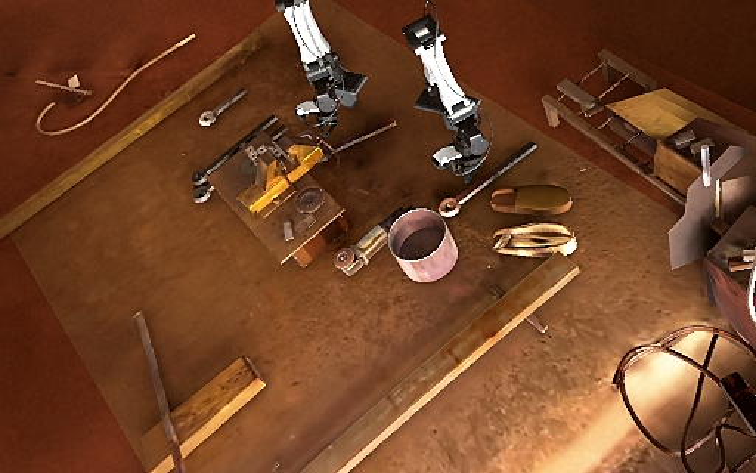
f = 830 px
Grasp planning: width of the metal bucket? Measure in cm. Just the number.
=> 17
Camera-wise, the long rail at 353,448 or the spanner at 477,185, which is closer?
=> long rail
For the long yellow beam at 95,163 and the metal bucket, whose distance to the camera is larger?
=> long yellow beam
